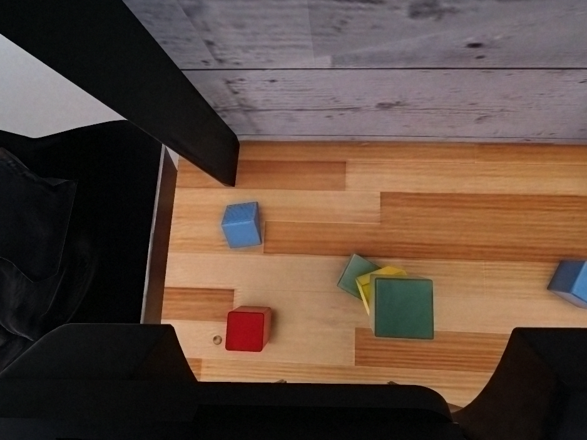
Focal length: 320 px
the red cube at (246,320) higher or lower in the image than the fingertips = higher
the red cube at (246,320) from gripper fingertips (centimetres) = 12.5
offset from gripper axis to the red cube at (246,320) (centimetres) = left 6.9; down 4.3
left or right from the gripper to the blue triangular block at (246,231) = left
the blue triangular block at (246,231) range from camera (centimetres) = 27.8
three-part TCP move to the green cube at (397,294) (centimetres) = right 3.1; up 3.0; forward 2.9
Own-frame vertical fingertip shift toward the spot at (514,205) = up
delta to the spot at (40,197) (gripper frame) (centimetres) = left 26.8; up 3.5; forward 15.9
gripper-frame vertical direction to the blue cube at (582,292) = down
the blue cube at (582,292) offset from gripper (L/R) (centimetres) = right 18.7
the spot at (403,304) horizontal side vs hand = right
